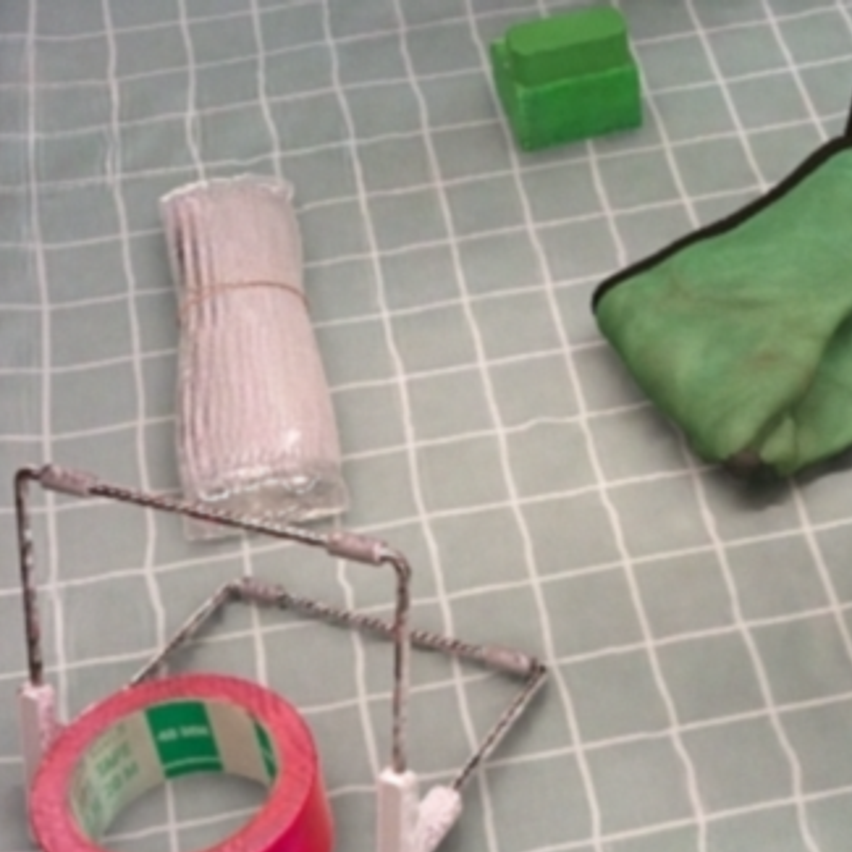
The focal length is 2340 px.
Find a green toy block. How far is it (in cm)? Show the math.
Pixel: (551, 64)
Edges: (553, 16), (581, 141)
Size in the image = sqrt((581 - 553)^2 + (141 - 16)^2) = 128 px
Physical size: about 6.4 cm
Depth = focal length * physical size / size in the image = 2340 * 6.4 / 128 = 117.0 cm
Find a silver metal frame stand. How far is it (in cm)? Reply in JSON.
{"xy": [399, 819], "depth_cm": 81.9}
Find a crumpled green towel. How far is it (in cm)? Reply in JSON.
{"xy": [730, 360], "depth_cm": 100.0}
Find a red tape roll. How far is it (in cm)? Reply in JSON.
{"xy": [79, 793], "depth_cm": 86.6}
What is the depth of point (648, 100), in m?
1.221
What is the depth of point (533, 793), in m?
0.895
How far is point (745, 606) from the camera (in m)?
0.961
